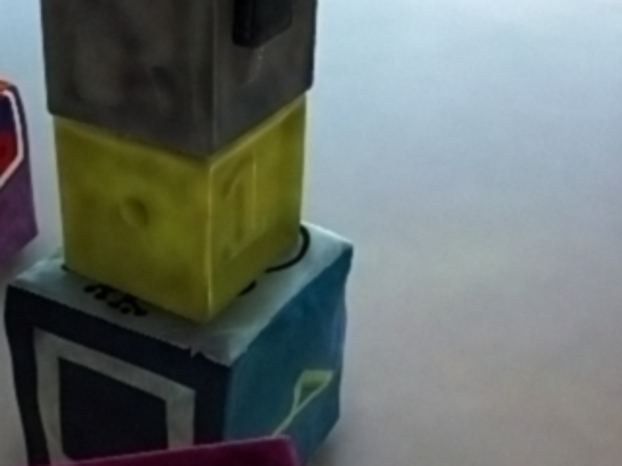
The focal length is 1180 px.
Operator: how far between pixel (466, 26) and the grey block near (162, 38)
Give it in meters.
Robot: 0.491 metres
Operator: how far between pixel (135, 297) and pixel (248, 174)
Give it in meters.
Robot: 0.051 metres
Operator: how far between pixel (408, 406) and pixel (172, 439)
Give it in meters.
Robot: 0.120 metres
